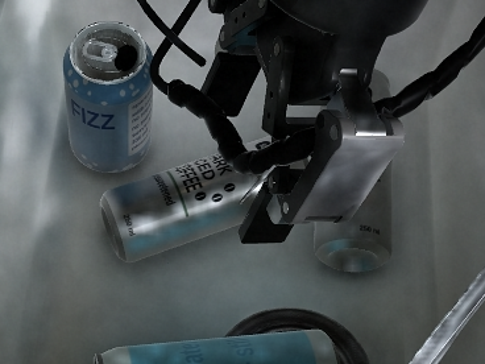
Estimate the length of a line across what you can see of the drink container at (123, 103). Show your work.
Actual size: about 6.3 cm
Opposite edges: (65, 96), (152, 96)
Size in the image = 152 - 65 = 87 px
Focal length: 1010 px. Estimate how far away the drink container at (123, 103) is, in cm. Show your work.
Depth = focal length * actual size / size in the image = 1010 * 6.3 / 87 = 73.1 cm
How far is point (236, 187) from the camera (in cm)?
73.6
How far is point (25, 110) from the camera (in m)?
0.73
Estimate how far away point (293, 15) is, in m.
0.37
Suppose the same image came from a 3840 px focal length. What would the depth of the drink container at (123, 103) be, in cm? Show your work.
Depth = focal length * actual size / size in the image = 3840 * 6.3 / 87 = 278.1 cm
